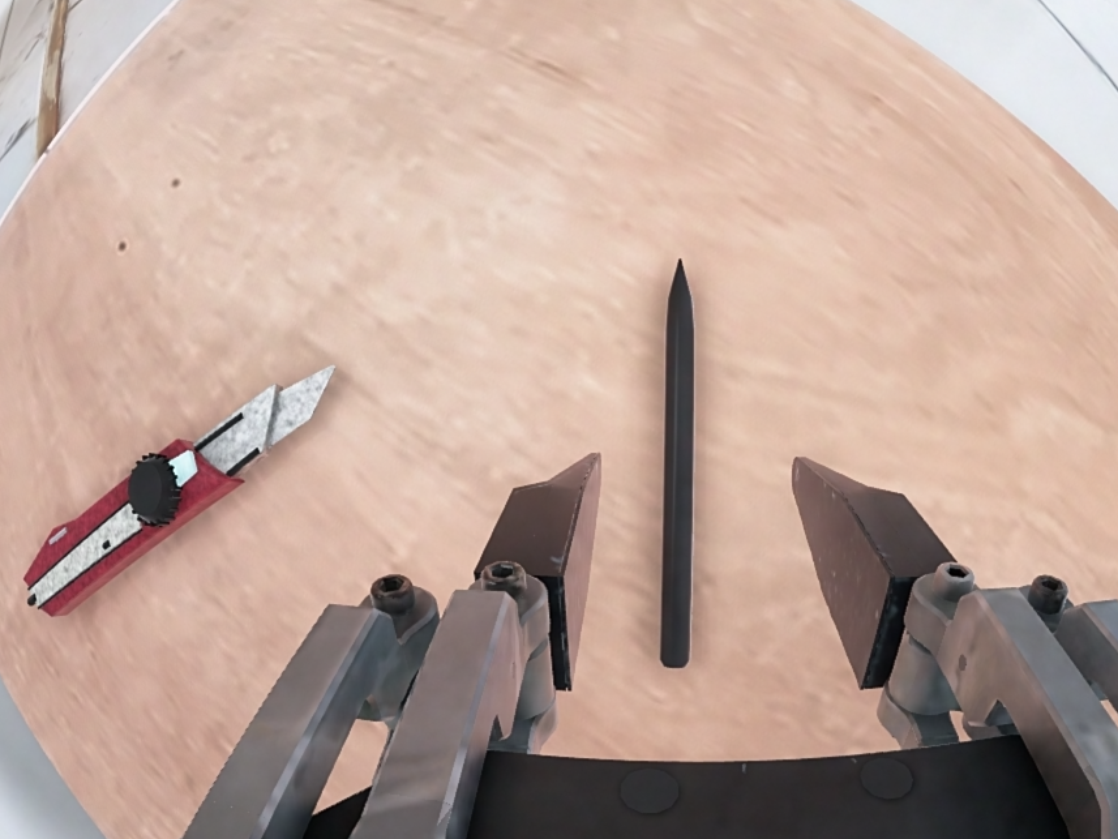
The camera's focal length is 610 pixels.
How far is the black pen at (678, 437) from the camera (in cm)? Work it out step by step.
True size ≈ 12.3 cm
Edge pixels: (675, 667), (682, 259)
Apparent size = √((682 - 675)² + (667 - 259)²) = 408 px
Distance = focal length × true size / apparent size = 610 × 12.3 / 408 = 18.4 cm
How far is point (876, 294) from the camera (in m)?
0.193
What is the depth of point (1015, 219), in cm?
19.7
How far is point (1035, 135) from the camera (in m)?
0.204
